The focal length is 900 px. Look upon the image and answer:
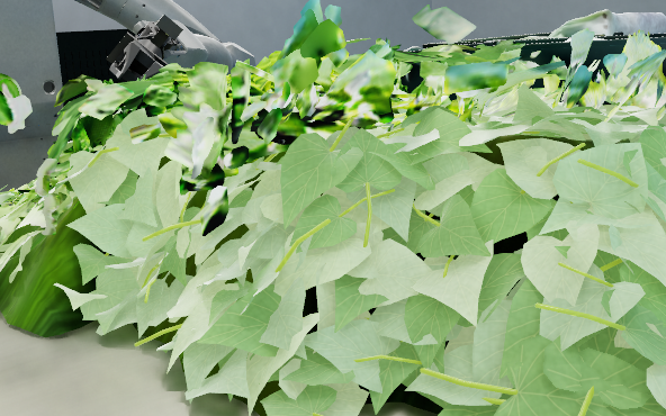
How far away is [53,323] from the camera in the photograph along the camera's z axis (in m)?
0.920

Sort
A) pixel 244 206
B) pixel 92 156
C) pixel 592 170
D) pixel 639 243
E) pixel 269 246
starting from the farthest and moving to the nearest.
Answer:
pixel 92 156, pixel 244 206, pixel 269 246, pixel 592 170, pixel 639 243

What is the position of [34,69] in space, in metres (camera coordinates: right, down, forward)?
(-0.639, -0.297, 1.940)

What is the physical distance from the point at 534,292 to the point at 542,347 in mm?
46

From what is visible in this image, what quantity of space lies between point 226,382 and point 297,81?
23.7cm

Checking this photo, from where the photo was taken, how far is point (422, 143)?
0.753 meters

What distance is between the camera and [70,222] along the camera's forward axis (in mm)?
1009

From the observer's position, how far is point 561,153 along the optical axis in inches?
28.15

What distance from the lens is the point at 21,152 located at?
2.003 meters

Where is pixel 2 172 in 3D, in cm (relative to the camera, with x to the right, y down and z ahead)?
(-72.2, -7.7, 198.2)

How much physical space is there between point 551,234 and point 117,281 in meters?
0.489

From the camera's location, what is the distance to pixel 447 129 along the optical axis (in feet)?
2.531

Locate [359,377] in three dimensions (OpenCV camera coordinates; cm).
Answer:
(1.9, 12.4, 66.4)

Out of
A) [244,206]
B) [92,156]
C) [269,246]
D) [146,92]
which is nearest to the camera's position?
[269,246]

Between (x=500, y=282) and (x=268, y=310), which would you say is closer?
(x=500, y=282)

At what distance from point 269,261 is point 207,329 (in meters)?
0.077

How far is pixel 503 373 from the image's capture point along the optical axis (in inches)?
24.43

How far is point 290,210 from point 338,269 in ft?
0.235

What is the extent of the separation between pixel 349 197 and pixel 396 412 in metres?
0.183

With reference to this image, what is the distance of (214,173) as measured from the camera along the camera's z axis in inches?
30.10

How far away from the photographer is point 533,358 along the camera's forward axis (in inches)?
23.96

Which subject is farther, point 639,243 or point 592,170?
point 592,170

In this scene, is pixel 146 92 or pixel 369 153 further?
pixel 146 92
